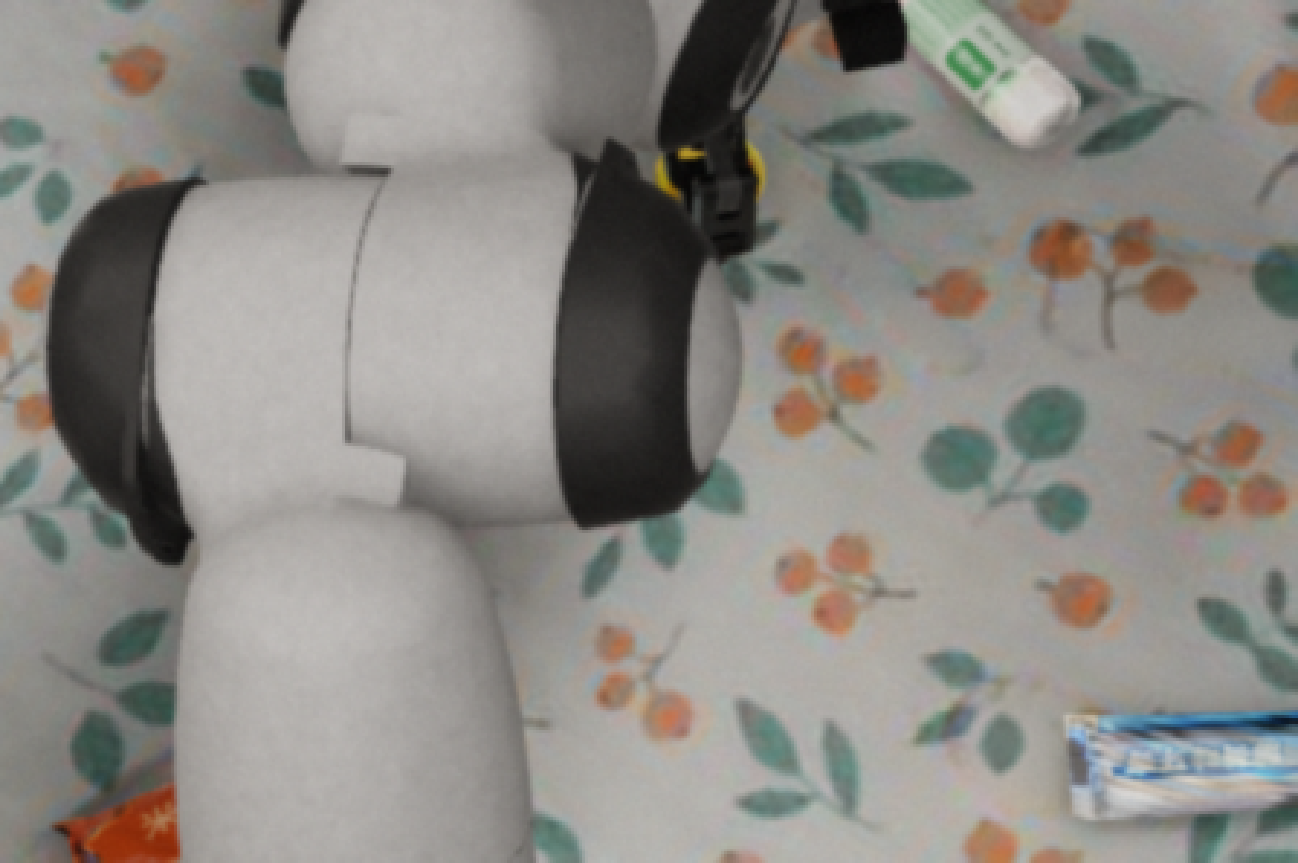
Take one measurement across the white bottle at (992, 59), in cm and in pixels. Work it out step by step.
Actual span ≈ 3.6 cm
Edges: (960, 92), (1018, 35)
Span in pixels = √((1018 - 960)² + (92 - 35)²) = 81 px
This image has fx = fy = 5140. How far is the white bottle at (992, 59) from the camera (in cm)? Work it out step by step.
Distance = focal length × actual span / span in pixels = 5140 × 3.6 / 81 = 228.4 cm
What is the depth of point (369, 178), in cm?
160.1
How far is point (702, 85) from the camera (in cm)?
193.1
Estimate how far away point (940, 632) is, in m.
2.146
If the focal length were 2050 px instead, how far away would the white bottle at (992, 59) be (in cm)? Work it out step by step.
Distance = focal length × actual span / span in pixels = 2050 × 3.6 / 81 = 91.1 cm
